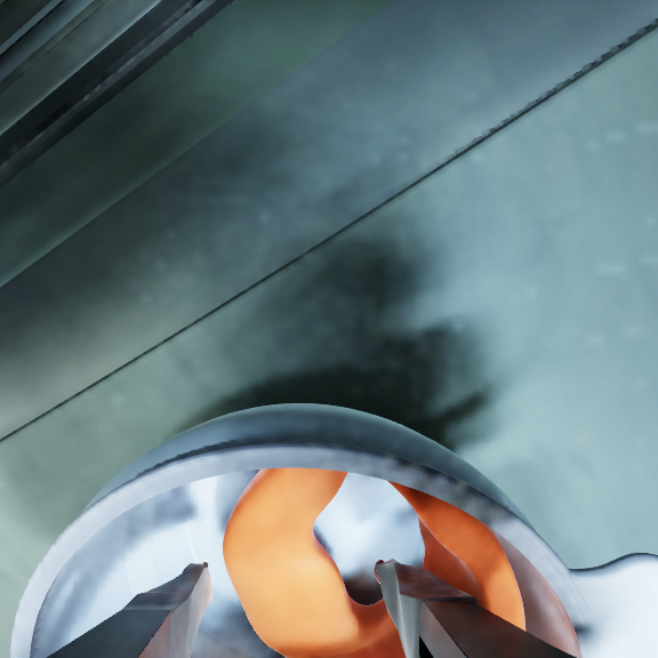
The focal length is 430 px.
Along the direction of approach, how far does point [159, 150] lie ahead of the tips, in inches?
0.7in
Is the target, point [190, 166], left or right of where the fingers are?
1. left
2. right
1
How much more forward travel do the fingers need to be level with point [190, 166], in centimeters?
1.8cm
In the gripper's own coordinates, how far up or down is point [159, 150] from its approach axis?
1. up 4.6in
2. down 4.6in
1
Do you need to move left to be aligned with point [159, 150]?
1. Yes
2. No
1
